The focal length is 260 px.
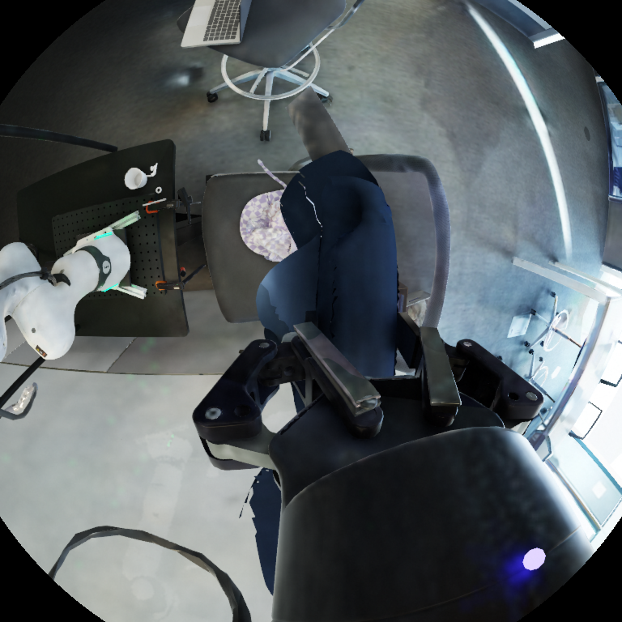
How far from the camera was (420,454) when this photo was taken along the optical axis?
0.124ft

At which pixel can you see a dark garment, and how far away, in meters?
(326, 271), 0.155 meters

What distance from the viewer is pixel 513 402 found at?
2.92 inches

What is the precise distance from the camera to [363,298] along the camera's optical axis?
147 millimetres

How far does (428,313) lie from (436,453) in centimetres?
50.7

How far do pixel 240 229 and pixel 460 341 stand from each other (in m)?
0.736

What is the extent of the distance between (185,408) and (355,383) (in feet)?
2.231

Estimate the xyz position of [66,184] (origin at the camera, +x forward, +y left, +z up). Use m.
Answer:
(0.485, 0.794, 0.411)

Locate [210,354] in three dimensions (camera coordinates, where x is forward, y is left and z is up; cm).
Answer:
(86.4, 35.8, -15.5)

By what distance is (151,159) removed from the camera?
531mm

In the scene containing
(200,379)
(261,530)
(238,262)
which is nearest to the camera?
(261,530)

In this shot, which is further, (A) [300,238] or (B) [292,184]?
(A) [300,238]

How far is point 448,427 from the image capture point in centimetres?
7.2

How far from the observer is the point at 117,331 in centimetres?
71.5

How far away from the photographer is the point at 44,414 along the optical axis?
45.7cm

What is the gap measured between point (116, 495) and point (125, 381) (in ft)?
1.458

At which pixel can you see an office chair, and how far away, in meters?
(261, 47), 0.491 meters

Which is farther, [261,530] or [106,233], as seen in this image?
[106,233]

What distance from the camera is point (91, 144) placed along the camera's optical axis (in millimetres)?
386
